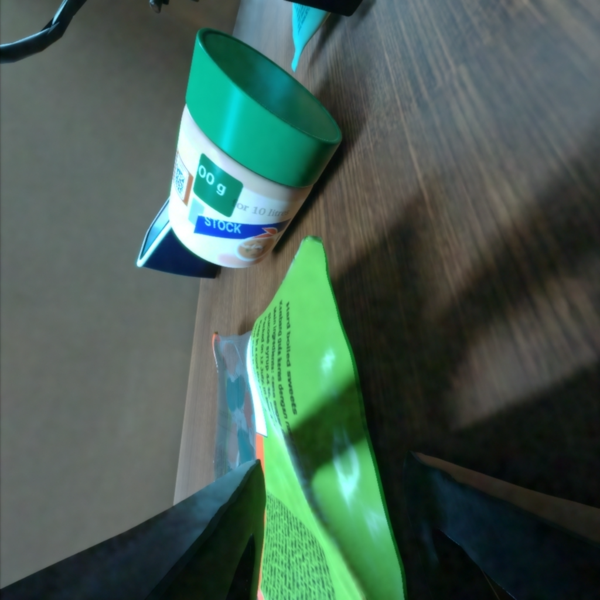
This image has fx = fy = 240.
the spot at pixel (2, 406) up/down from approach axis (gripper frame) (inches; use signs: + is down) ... 2.9
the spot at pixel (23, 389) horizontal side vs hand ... left
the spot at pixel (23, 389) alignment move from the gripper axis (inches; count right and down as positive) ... [-14.2, 2.2]
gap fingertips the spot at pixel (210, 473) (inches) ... 8.0
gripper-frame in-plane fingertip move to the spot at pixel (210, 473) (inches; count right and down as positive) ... [-3.4, 4.0]
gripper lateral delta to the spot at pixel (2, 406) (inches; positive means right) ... -14.5
